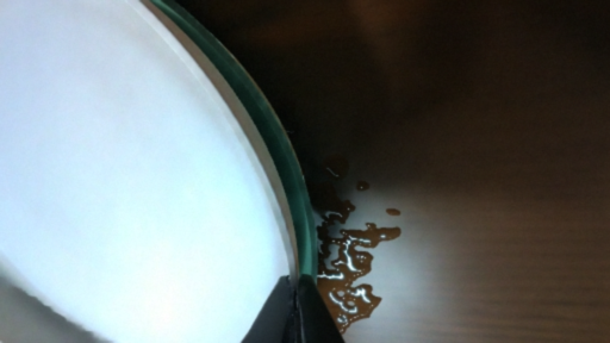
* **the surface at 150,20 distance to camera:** 6 centimeters
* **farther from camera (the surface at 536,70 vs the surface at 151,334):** The surface at 151,334
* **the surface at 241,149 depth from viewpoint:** 9 centimeters
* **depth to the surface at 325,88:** 10 centimeters
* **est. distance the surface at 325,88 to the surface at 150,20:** 5 centimeters
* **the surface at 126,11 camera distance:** 9 centimeters
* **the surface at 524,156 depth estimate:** 10 centimeters
